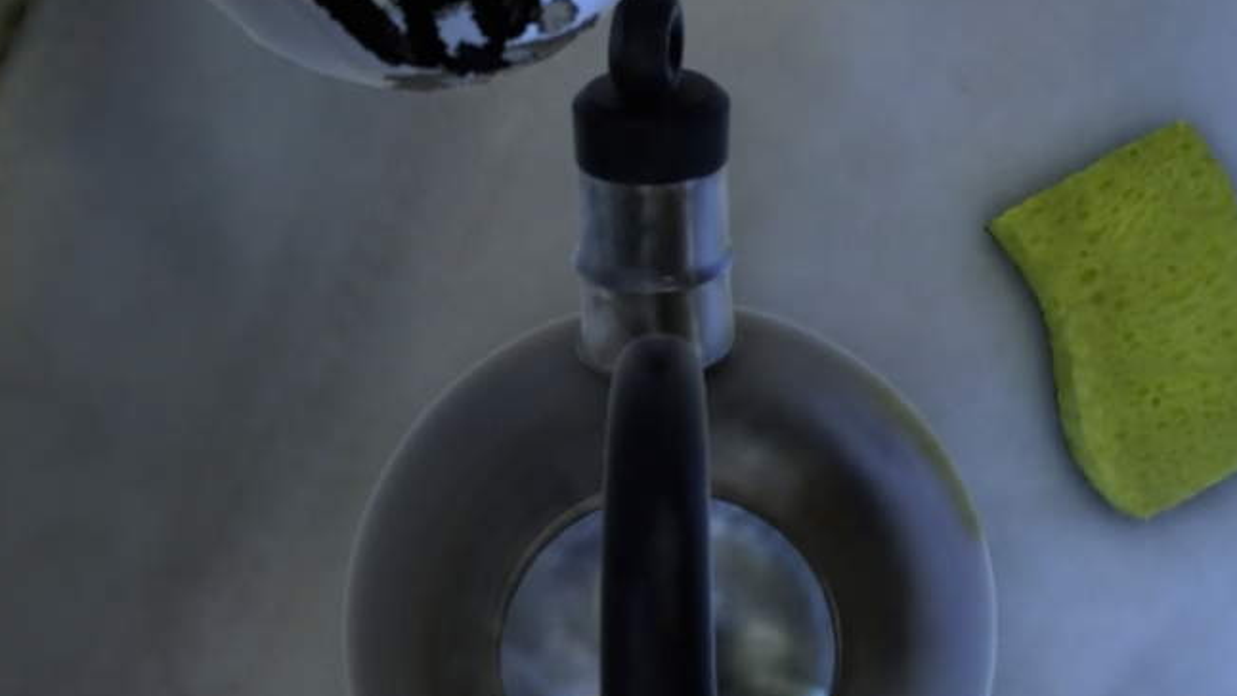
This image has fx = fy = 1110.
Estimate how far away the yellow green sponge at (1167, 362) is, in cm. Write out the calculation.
True size ≈ 11.5 cm
Opposite edges: (1092, 164), (1213, 483)
Apparent size = √((1213 - 1092)² + (483 - 164)²) = 341 px
Depth = focal length × true size / apparent size = 1110 × 11.5 / 341 = 37.4 cm
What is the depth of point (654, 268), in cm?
24.9
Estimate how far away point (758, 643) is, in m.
0.242
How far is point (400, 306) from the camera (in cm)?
38.4
